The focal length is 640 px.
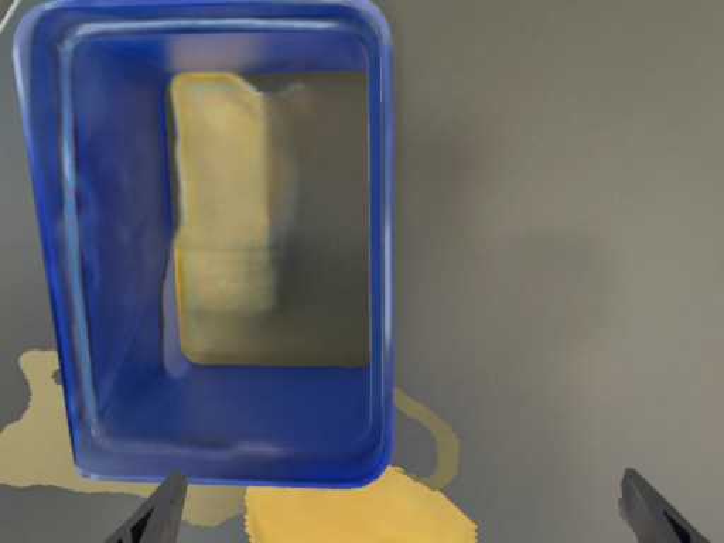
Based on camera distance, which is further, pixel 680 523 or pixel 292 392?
pixel 292 392

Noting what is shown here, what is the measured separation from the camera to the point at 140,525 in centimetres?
10.9

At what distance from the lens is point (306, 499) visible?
30.4cm

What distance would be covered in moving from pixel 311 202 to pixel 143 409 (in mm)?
104

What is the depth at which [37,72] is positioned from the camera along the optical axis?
0.619ft

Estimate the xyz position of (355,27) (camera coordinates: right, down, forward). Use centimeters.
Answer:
(-0.2, -7.0, 18.5)

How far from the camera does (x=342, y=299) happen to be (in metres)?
0.273

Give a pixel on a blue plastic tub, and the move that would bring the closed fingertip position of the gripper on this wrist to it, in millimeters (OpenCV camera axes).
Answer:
(82, 130), offset (-97, -88, 79)

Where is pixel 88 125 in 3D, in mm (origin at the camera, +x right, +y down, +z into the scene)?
(-89, -47, 209)

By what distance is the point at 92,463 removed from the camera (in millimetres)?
208

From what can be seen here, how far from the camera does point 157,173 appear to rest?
0.261 meters

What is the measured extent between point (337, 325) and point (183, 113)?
109 mm

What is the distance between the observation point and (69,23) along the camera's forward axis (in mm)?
190

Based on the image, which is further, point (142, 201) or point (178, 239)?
point (178, 239)

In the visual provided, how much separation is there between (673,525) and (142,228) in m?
0.204

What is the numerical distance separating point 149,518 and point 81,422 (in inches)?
4.42

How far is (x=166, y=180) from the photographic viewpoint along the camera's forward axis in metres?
0.269

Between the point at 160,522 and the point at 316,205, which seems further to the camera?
the point at 316,205
